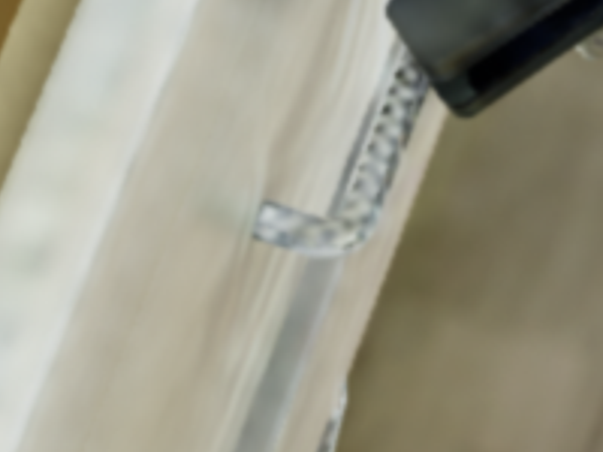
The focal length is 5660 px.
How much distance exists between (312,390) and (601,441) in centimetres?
50.2

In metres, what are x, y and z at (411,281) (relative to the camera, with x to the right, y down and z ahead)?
(0.033, 0.017, 1.680)

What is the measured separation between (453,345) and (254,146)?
24.47 inches

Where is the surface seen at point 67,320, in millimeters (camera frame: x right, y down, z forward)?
(-37, 15, 890)

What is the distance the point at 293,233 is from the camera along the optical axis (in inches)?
42.46

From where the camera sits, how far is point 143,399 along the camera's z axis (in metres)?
1.022

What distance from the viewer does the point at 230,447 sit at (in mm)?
1133

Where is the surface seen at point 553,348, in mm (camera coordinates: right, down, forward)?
(74, 36, 1670)

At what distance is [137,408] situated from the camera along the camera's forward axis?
3.342 ft

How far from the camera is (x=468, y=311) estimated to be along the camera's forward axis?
1675 millimetres

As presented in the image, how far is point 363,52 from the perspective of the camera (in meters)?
1.143

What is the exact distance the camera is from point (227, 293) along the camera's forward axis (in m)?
1.074

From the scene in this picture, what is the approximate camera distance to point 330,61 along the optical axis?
110.7cm

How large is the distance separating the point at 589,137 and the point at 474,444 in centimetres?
10.5

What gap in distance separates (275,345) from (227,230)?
0.321 feet

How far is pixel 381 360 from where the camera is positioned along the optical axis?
1.669 m
